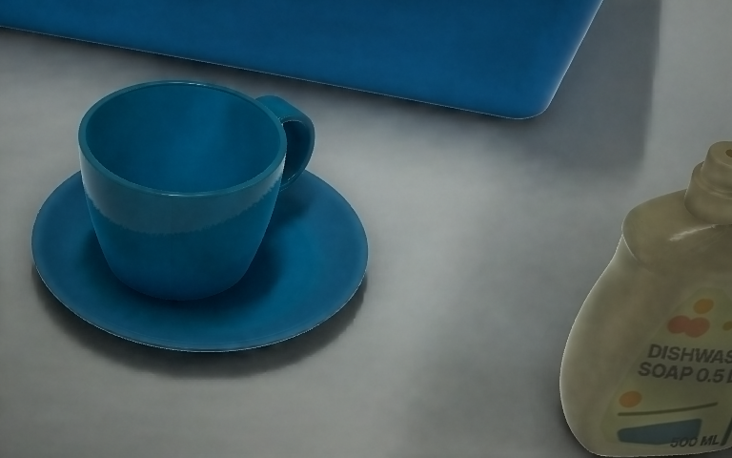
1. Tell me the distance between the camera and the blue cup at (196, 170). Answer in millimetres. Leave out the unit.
479
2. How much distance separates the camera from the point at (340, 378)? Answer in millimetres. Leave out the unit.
440
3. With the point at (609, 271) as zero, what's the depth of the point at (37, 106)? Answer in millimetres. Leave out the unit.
126
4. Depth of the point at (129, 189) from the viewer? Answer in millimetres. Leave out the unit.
422
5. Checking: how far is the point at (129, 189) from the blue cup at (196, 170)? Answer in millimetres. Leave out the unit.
59
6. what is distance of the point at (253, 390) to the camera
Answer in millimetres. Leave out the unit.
432
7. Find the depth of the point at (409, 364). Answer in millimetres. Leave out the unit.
447
